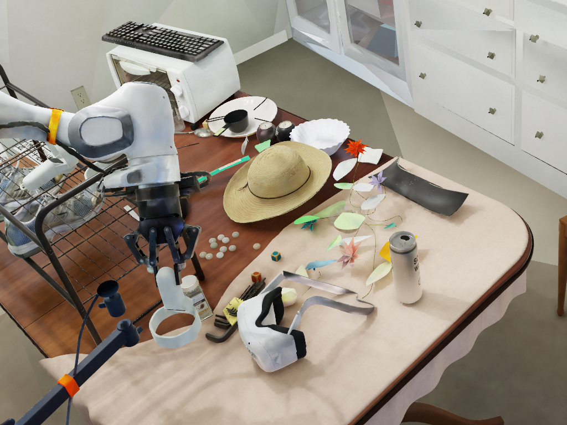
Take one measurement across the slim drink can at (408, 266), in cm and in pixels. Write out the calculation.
Actual size: about 5.6 cm
Edge pixels: (392, 268), (419, 265)
Size in the image = sqrt((419 - 392)^2 + (268 - 265)^2) = 27 px
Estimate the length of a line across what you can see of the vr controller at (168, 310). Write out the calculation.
Actual size: about 11.8 cm
Edge pixels: (157, 284), (184, 344)
Size in the image = sqrt((184 - 157)^2 + (344 - 284)^2) = 66 px
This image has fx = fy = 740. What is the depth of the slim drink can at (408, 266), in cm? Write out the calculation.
Depth = focal length * actual size / size in the image = 740 * 5.6 / 27 = 153.5 cm
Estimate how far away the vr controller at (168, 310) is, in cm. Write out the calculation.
Depth = focal length * actual size / size in the image = 740 * 11.8 / 66 = 132.3 cm
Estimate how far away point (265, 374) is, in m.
1.540
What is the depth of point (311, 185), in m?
1.912
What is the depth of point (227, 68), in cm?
234.5
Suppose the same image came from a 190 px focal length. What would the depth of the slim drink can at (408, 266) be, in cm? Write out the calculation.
Depth = focal length * actual size / size in the image = 190 * 5.6 / 27 = 39.4 cm
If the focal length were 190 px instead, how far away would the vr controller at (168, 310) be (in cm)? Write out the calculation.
Depth = focal length * actual size / size in the image = 190 * 11.8 / 66 = 34.0 cm
